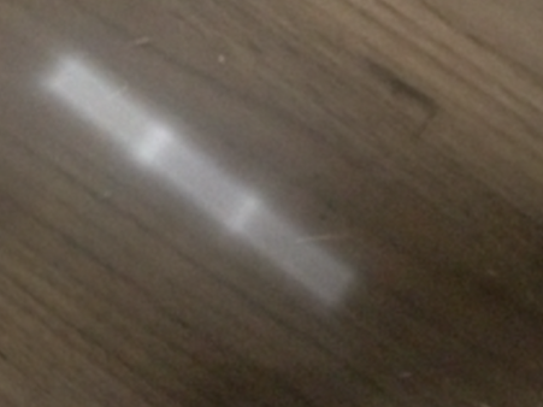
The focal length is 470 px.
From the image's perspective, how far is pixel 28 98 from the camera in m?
0.142

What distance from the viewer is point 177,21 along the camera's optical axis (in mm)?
132

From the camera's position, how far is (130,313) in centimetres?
14.1

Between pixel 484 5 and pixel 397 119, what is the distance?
0.040 meters

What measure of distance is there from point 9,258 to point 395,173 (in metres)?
0.107

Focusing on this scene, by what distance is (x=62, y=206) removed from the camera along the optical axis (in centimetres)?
14.2

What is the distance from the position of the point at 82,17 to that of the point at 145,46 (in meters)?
0.020

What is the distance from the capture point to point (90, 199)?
140mm

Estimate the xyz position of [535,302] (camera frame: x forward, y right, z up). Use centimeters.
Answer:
(12.1, 7.1, -2.6)

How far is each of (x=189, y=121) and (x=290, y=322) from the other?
61 millimetres

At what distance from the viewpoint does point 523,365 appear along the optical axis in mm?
122

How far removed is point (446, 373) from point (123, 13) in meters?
0.132

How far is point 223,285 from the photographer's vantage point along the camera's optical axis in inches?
5.33

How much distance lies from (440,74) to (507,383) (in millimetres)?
84

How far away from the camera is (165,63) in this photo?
13.4cm

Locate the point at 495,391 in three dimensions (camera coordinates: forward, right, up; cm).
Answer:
(12.4, 6.0, -4.9)

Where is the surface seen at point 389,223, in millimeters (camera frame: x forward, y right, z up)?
(126, 33, -5)

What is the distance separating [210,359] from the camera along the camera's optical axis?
0.137 m
